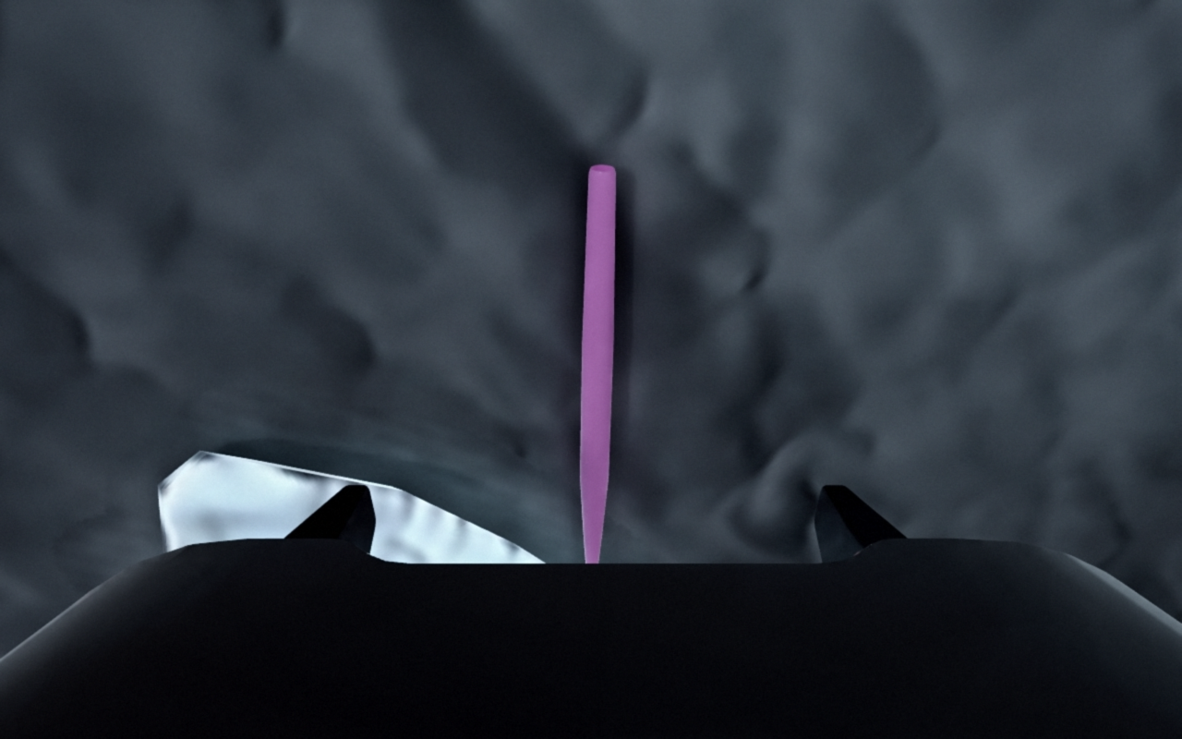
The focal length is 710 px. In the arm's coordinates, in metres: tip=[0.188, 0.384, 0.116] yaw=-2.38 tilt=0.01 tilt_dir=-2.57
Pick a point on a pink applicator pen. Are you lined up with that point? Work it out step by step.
Pink applicator pen: pixel (601, 379)
Where the gripper would land: (593, 404)
Error right in the image ~ 0.002 m
Error up in the image ~ 0.008 m
Image right, in the arm's axes = (cos(yaw), sin(yaw)) = (cos(-2.38), sin(-2.38)) = (-0.724, -0.690)
Image up, in the arm's axes = (-sin(yaw), cos(yaw)) = (0.690, -0.724)
Move = error right * image right + error up * image up = 0.002 * (-0.724, -0.690) + 0.008 * (0.690, -0.724) = (0.004, -0.007) m
New position = tip + move = (0.188, 0.384) + (0.004, -0.007) = (0.192, 0.377) m
Length of the move = sqrt(0.004**2 + (-0.007)**2) = 0.008 m
Lined up (within 0.02 m)? 0.008 < 0.02, so yes
